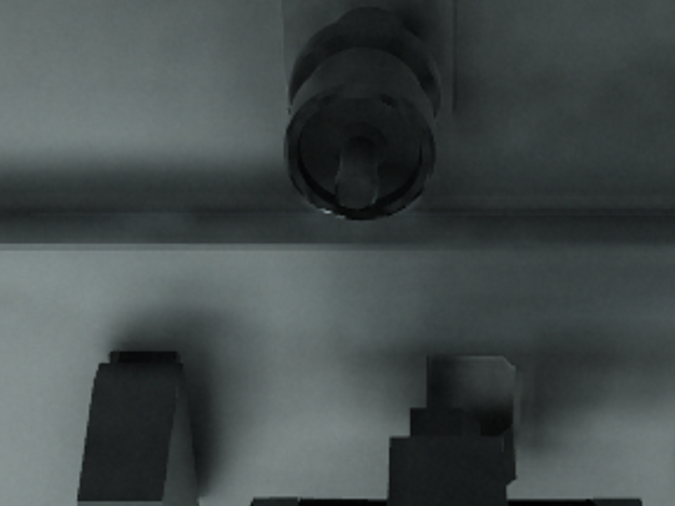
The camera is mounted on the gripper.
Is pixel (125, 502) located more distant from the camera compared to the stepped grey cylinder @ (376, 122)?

Yes.

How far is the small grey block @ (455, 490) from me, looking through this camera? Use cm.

About 14.3 cm.

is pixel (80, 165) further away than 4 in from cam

Yes.

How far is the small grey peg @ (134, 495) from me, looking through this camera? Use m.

About 0.149 m.

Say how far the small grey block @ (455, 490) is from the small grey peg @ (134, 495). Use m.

About 0.034 m.

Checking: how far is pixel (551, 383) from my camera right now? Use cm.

About 16.1 cm.

